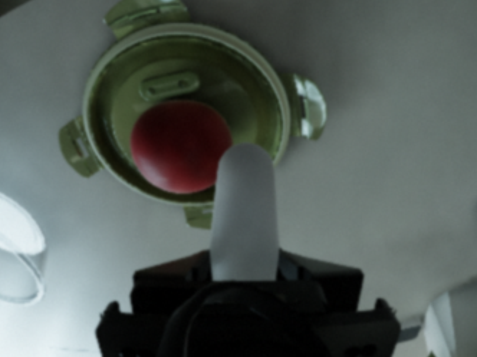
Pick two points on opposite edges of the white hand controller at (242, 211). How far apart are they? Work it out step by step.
Physical size ~ 3.1 cm
Endpoints: (212, 211), (276, 211)
Size in the image = 276 - 212 = 64 px
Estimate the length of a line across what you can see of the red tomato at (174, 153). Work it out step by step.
Physical size ~ 6.2 cm
Endpoints: (160, 187), (197, 102)
Size in the image = sqrt((197 - 160)**2 + (187 - 102)**2) = 93 px
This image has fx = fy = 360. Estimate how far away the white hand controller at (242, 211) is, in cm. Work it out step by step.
Depth = focal length * physical size / size in the image = 360 * 3.1 / 64 = 17.4 cm
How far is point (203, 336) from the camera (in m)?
0.10
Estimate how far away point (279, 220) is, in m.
0.34
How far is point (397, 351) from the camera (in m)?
0.57
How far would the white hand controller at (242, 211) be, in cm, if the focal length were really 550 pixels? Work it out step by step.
Depth = focal length * physical size / size in the image = 550 * 3.1 / 64 = 26.6 cm
